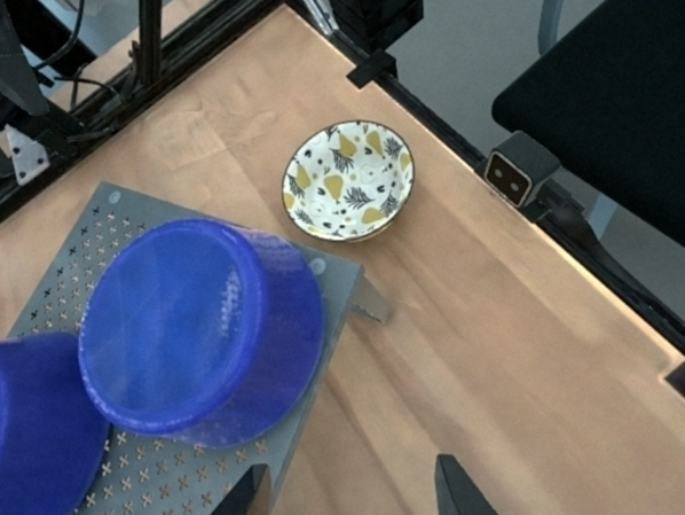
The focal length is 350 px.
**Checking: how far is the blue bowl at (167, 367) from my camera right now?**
That's 14.8 centimeters.

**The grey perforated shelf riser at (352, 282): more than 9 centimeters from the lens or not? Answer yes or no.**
yes

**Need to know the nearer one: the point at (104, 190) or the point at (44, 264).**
That's the point at (104, 190).

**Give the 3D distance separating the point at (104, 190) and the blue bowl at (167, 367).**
I'd say 18.2 centimeters.

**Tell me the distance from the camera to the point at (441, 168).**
The camera is 34.3 centimeters from the point at (441, 168).

